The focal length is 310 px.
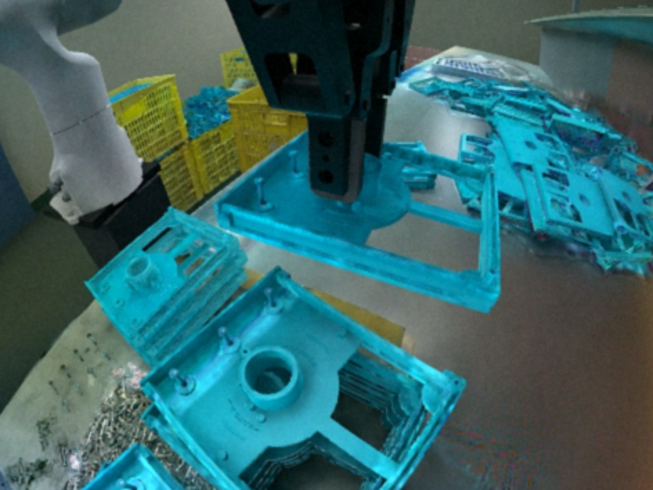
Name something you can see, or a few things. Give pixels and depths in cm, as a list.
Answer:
- flat beige sheet (93, 396): 18.6 cm

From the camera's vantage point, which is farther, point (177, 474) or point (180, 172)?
point (180, 172)

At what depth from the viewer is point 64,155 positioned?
0.337 metres

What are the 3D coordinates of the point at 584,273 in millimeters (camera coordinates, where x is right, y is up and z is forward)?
(307, -34, 283)

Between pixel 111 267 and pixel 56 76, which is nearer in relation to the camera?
pixel 111 267

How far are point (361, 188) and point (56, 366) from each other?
0.315m

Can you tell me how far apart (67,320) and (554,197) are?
179.4 centimetres

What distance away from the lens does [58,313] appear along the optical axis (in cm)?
115.1

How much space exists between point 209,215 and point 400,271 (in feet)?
1.096

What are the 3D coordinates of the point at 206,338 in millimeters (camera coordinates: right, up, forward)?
(-60, -46, 144)

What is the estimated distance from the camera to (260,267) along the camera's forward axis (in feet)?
1.033

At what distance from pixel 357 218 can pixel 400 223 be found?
0.239 metres

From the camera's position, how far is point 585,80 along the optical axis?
69.6 centimetres

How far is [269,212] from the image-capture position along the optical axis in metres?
0.133

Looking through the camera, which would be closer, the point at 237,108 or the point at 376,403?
the point at 376,403

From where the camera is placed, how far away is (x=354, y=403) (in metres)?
0.188

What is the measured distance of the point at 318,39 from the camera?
61mm

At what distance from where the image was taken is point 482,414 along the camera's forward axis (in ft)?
0.631
